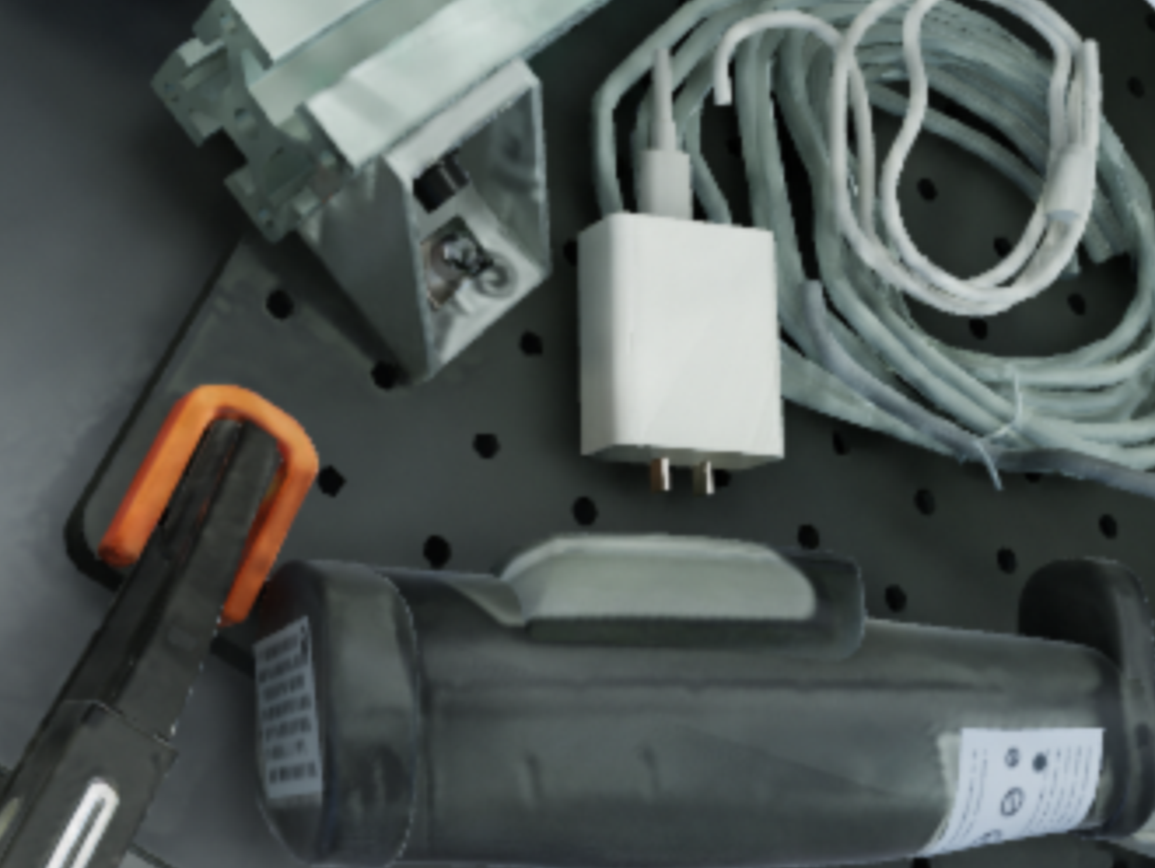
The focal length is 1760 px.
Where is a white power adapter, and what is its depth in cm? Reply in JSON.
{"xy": [642, 383], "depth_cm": 34.8}
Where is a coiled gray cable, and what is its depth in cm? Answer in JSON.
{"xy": [1083, 155], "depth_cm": 40.9}
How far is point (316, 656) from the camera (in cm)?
28.2
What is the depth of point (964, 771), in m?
0.32
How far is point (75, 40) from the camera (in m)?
0.35
